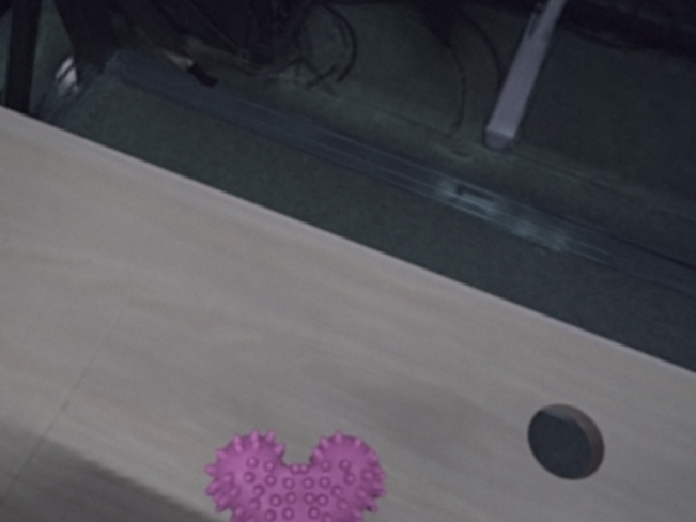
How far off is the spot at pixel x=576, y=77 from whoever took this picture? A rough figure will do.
145 cm from the camera.
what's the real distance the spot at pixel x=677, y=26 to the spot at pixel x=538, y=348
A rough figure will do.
They're about 153 cm apart.
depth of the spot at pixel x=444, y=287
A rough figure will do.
The camera is 40 cm from the spot at pixel x=444, y=287.
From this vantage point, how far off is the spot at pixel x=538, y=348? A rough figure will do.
Approximately 38 cm.
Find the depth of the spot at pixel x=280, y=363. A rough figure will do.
Roughly 35 cm.
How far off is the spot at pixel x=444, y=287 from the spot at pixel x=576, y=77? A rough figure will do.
The distance is about 124 cm.
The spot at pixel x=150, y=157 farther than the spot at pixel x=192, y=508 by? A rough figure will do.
88 cm behind.
